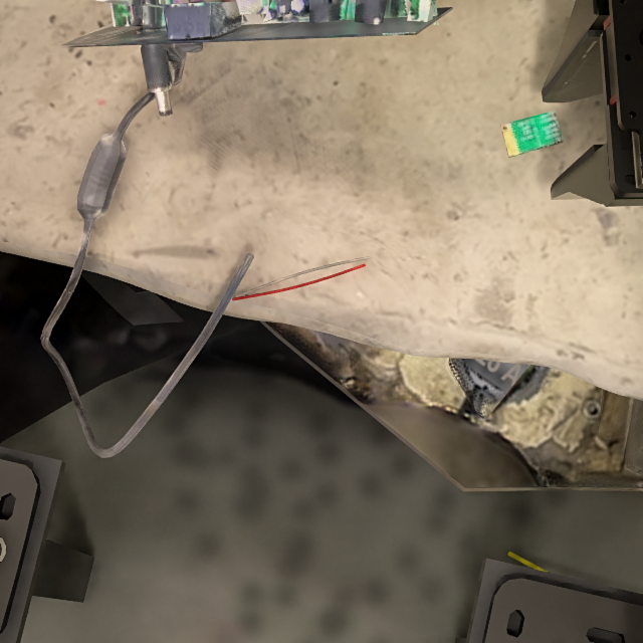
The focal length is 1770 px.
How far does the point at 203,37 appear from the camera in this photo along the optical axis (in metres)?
0.62

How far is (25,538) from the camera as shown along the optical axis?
2.226 feet

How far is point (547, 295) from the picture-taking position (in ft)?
2.37

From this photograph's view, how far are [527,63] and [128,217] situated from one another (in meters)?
0.18

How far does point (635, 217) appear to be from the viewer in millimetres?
730

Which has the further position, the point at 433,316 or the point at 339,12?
the point at 433,316

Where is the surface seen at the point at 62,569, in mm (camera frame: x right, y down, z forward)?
(-207, 198, 1420)

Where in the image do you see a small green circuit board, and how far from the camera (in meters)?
(541, 135), 0.732 meters

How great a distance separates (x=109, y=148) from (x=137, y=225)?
37mm

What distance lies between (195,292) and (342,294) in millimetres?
61

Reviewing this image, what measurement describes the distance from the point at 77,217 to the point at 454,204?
0.507ft

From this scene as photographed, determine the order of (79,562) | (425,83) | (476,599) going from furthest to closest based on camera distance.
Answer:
(79,562) > (425,83) > (476,599)

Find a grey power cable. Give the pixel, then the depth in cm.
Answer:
(97, 182), 70.9 cm

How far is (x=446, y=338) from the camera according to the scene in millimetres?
724

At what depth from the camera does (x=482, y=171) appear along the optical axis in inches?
28.81

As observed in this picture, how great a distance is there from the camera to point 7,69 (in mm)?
735

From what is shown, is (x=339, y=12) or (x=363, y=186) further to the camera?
(x=363, y=186)

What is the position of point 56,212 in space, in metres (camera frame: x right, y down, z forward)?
(-0.108, -0.045, 0.724)

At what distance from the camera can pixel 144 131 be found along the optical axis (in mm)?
732
